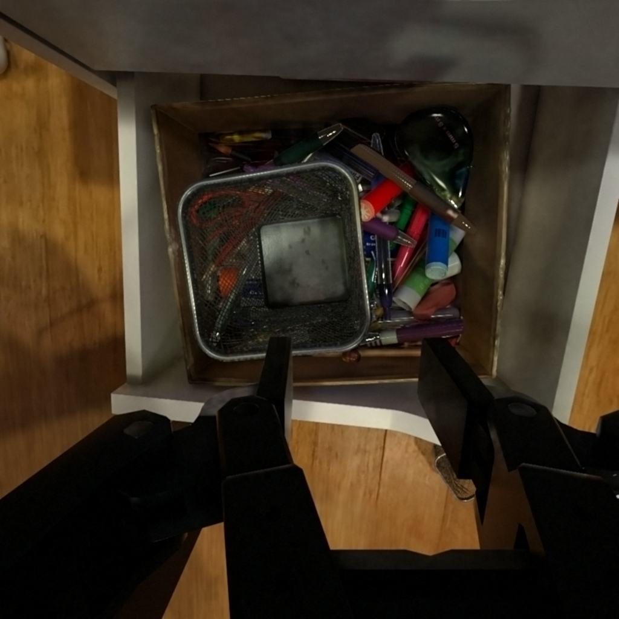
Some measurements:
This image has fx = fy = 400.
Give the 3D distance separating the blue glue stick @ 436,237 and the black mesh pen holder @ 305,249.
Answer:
9.9 centimetres.
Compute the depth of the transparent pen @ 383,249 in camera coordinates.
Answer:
30.7 centimetres.
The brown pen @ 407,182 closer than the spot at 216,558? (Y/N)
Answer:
Y.
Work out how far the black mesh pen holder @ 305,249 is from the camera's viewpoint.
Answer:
31.4 centimetres.
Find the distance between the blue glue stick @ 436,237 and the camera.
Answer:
29.5 centimetres.
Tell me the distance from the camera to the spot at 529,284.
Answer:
32.3 centimetres.
